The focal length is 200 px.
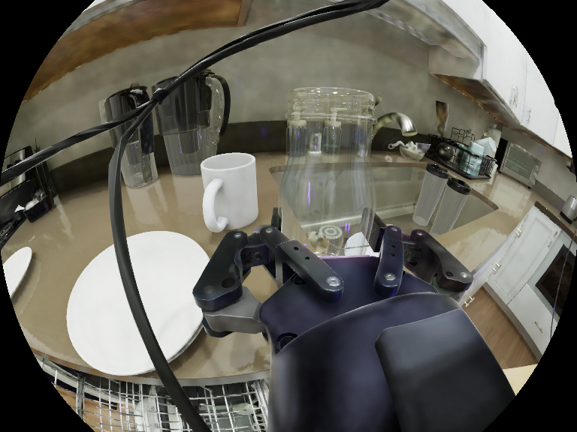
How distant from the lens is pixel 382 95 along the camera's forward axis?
2.138 feet

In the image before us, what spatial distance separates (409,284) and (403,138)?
36.86 inches

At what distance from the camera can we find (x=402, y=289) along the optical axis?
7.7 centimetres

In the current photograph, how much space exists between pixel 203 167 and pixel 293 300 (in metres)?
0.23

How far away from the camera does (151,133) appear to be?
362mm

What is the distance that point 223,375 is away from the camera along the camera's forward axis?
12.6cm

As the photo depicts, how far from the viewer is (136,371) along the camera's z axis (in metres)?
0.09

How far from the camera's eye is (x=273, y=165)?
542mm

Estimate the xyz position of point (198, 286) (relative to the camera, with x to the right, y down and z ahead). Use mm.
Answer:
(-38, 30, 75)

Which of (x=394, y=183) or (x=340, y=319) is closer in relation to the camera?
(x=340, y=319)

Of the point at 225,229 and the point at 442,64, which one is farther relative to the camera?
the point at 442,64

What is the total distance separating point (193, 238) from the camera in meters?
0.28

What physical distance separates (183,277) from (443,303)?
0.741 feet

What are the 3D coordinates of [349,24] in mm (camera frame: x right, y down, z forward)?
(221, -691, 459)

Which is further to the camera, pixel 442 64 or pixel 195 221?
pixel 442 64

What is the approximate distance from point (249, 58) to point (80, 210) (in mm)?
660

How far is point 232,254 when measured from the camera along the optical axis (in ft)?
0.32

